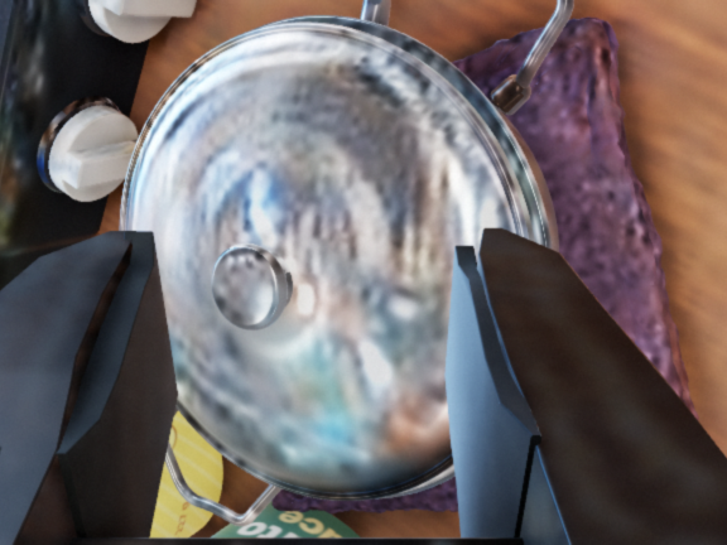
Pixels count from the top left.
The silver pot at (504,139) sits 147 millimeters from the camera.
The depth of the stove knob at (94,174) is 227 millimeters.
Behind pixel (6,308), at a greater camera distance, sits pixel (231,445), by 105 millimeters.
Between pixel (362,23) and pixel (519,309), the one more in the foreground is pixel (519,309).
